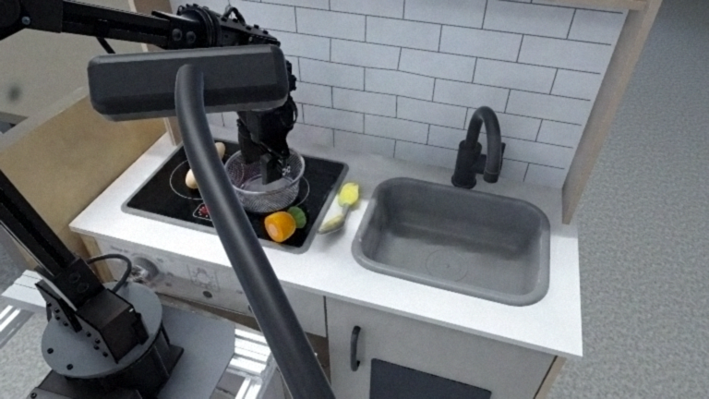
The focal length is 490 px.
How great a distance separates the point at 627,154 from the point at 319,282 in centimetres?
174.6

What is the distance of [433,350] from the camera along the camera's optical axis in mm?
604

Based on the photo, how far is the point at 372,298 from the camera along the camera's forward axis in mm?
571

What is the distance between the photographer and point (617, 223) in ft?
5.348

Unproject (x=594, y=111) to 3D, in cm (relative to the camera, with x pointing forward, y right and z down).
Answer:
(60.6, 29.7, -10.9)

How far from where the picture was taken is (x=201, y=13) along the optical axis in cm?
40.1

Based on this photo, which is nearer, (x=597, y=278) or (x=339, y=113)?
(x=339, y=113)

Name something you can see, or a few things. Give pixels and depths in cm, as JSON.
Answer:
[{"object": "orange toy food", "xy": [274, 227], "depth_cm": 61.4}]

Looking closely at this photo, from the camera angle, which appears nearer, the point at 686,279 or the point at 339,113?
the point at 339,113

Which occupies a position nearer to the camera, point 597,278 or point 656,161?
point 597,278

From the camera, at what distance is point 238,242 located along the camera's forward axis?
165mm

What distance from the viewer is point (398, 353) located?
632 millimetres

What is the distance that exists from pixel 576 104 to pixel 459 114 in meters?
0.150

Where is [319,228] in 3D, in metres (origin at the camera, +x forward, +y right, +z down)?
(0.655, -0.046, 0.039)

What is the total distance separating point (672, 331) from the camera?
4.340 ft

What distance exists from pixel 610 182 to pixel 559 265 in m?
1.367

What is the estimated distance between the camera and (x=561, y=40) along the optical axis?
0.584 metres

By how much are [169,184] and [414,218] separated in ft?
1.203
